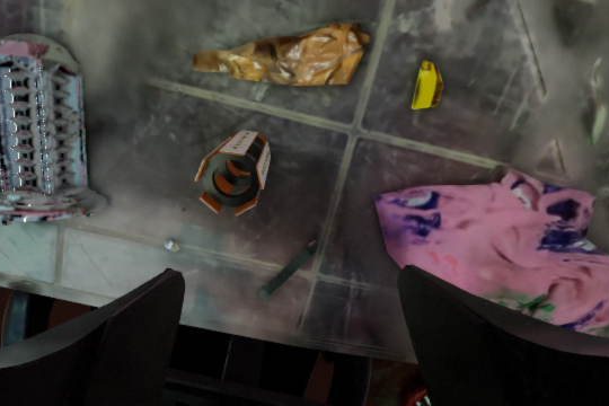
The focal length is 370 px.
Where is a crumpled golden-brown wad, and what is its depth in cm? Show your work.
Pixel: (341, 42)
Endpoints: (193, 63), (362, 52)
Size in the image = sqrt((362 - 193)**2 + (63 - 52)**2) = 169 px
Physical size ~ 13.5 cm
Depth = focal length * physical size / size in the image = 370 * 13.5 / 169 = 29.6 cm
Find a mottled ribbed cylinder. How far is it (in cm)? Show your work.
Pixel: (53, 64)
Endpoints: (24, 34), (42, 221)
Size in the image = sqrt((42 - 24)**2 + (221 - 34)**2) = 188 px
Physical size ~ 13.6 cm
Depth = focal length * physical size / size in the image = 370 * 13.6 / 188 = 26.8 cm
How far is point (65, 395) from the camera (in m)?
0.076
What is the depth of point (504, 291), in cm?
31.1
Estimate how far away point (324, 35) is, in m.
0.277
